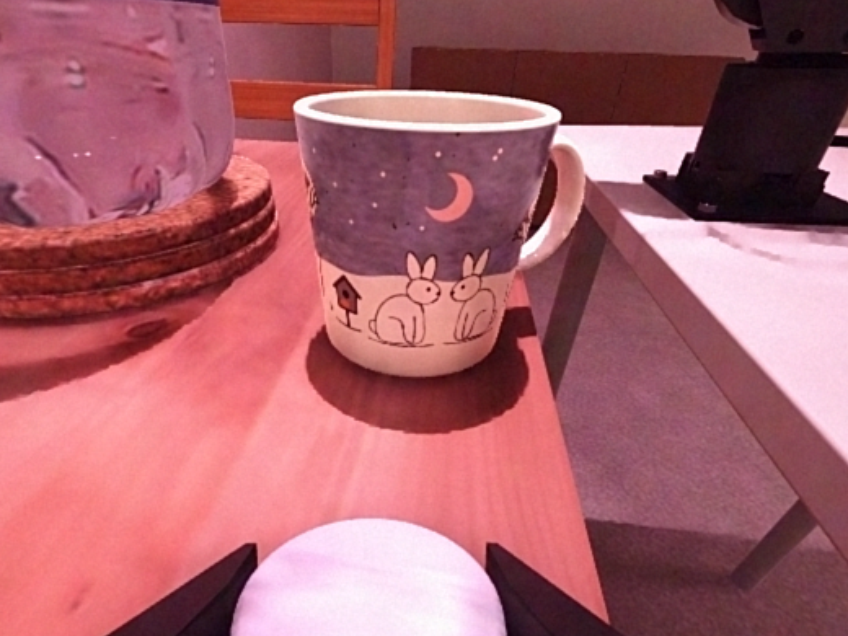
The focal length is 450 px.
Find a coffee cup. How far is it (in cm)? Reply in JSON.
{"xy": [446, 251], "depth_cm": 12.7}
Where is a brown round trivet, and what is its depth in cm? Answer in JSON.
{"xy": [165, 292], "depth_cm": 19.8}
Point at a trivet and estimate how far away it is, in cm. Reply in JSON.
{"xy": [97, 271], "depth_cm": 18.0}
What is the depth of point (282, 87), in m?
0.822
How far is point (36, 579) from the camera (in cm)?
9.9
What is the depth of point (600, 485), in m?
1.048
